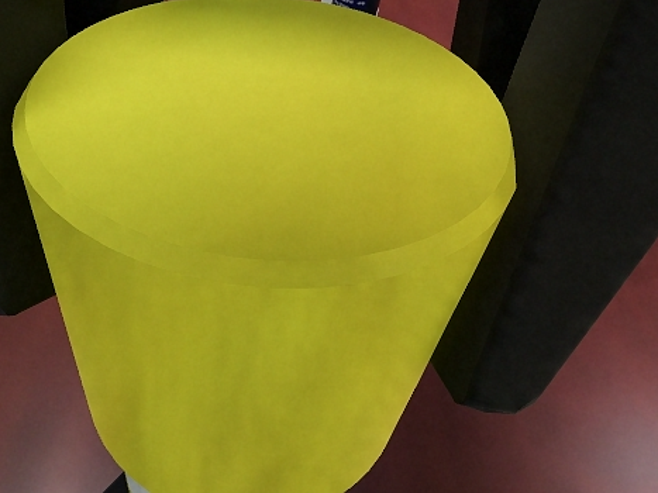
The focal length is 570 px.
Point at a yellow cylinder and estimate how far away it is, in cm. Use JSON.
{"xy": [252, 244], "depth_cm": 2.1}
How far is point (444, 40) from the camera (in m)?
0.390
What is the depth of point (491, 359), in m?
0.026
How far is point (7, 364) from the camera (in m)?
0.198
